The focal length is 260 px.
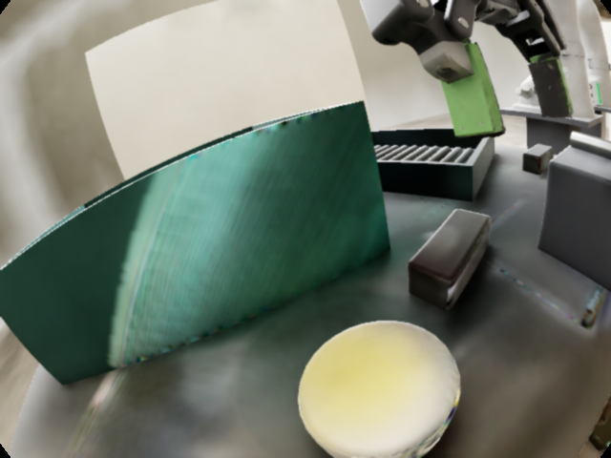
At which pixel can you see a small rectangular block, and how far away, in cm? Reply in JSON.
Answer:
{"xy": [446, 281], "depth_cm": 12.6}

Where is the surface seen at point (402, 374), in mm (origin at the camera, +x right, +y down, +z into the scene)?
(37, 56, 83)

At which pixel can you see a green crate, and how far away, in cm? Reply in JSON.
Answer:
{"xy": [303, 185], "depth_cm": 15.9}

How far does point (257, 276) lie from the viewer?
16.9 centimetres

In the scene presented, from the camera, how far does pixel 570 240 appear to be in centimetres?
11.0

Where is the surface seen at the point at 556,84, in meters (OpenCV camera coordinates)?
(0.149, -0.086, 0.082)

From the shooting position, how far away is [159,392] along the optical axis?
0.13 m

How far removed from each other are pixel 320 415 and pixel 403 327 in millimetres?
52

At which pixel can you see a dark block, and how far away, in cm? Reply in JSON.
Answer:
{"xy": [538, 154], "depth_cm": 22.9}

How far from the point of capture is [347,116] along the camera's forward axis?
15.3 cm

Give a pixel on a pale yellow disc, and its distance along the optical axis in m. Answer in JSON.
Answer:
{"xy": [402, 377], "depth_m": 0.082}

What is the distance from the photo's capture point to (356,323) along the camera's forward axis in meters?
0.15

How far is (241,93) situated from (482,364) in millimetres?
1988

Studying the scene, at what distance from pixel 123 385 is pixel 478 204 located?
35.9 cm

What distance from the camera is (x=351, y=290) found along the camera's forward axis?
177 mm

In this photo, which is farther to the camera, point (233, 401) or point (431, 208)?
point (431, 208)

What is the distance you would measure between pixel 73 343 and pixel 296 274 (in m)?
0.19

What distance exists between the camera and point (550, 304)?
101mm

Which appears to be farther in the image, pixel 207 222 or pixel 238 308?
pixel 238 308

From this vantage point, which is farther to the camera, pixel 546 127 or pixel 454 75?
pixel 546 127

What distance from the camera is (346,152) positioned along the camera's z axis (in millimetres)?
162
